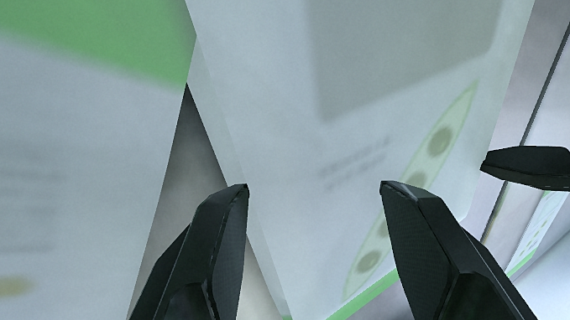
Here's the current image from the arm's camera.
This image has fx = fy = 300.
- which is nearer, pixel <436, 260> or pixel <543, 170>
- Pixel <436, 260>.
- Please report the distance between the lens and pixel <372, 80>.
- 93 millimeters.
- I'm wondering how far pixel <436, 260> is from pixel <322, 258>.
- 65 millimeters.
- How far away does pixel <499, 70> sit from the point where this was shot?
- 126 millimeters.
